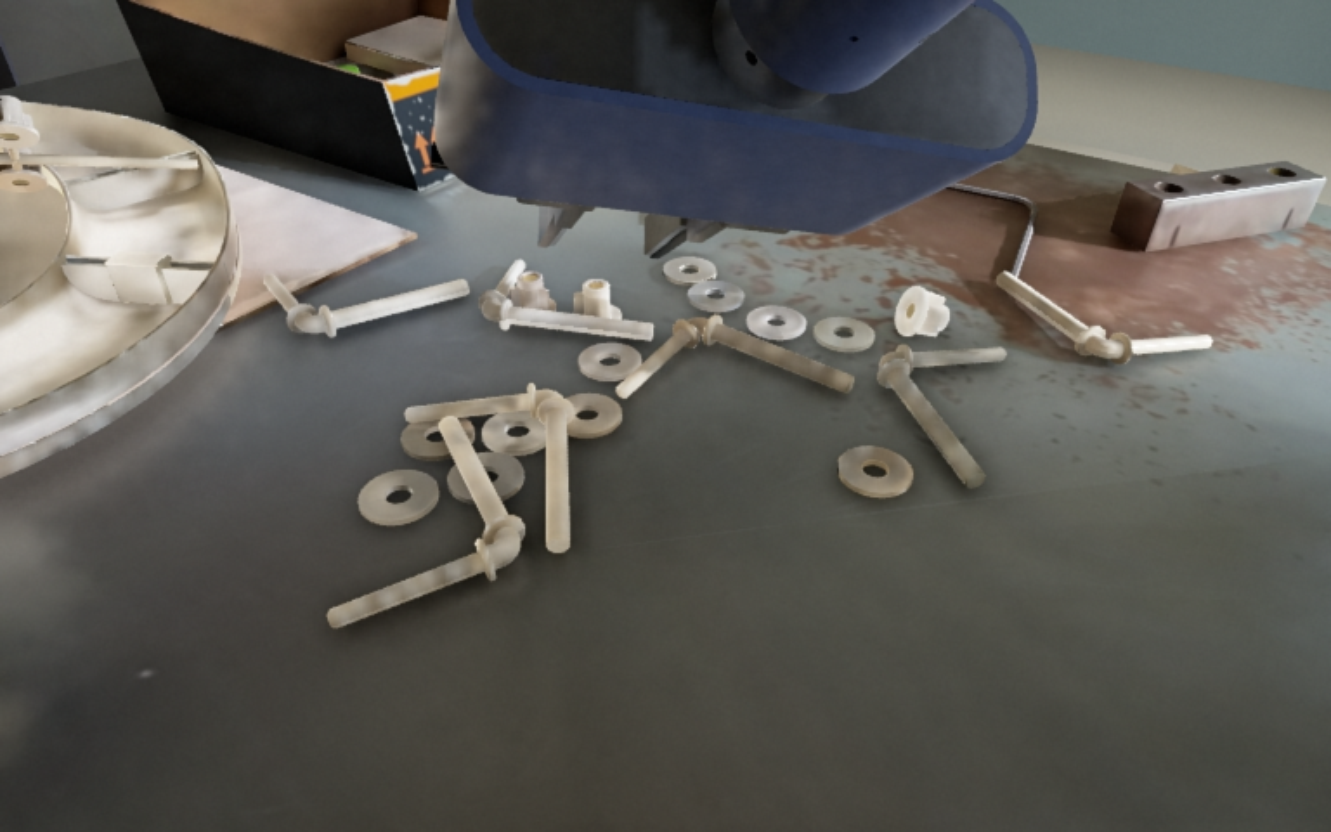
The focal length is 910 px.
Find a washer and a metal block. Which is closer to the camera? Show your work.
Washer: at (593, 352), depth ≈ 41.5 cm
Metal block: at (1222, 210), depth ≈ 51.2 cm
Compare the depths: 41.5 < 51.2
Closer: washer
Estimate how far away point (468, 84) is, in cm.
22.2
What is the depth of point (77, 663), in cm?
27.6
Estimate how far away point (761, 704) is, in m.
0.268
